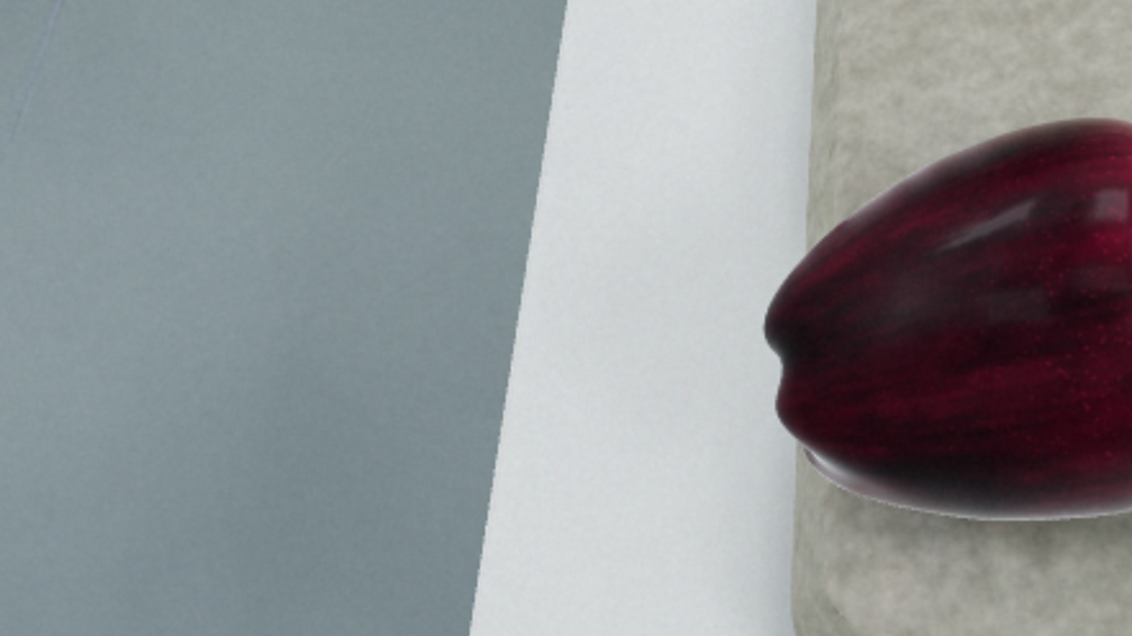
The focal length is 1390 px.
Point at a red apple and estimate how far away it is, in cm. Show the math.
Location: (935, 319)
Endpoints: (976, 143), (1035, 520)
Size in the image = √((1035 - 976)² + (520 - 143)²) = 382 px
True size ≈ 6.1 cm
Distance = focal length × true size / size in the image = 1390 × 6.1 / 382 = 22.2 cm
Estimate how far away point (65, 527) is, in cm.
116.2
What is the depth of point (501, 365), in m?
1.16
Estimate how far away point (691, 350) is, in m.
0.34
